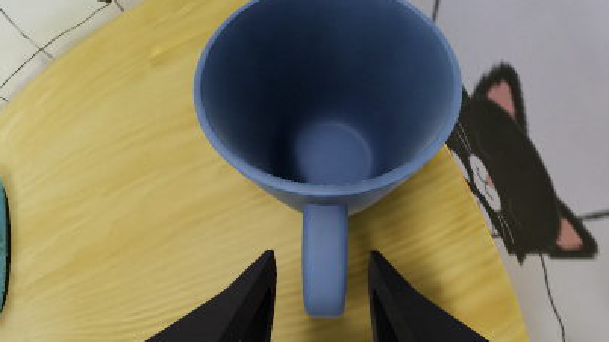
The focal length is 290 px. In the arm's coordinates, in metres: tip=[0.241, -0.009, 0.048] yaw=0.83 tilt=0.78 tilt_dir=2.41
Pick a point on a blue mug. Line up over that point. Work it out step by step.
Blue mug: at (361, 120)
Going straight down, the gripper lands at: (323, 261)
Offset right in the picture ≈ 0.023 m
Offset up in the picture ≈ 0.086 m
Picture right, in the arm's axes = (cos(yaw), sin(yaw)) = (cos(0.83), sin(0.83)) = (0.675, 0.738)
Picture up, in the arm's axes = (-sin(yaw), cos(yaw)) = (-0.738, 0.675)
Move = offset right × picture right + offset up × picture up = 0.023 × (0.675, 0.738) + 0.086 × (-0.738, 0.675) = (-0.048, 0.075) m
Target = tip + move = (0.241, -0.009) + (-0.048, 0.075) = (0.193, 0.066) m
Length of the move = √((-0.048)² + 0.075²) = 0.089 m
Lined up before the move (within 0.02 m)? 0.089 ≥ 0.02, so no
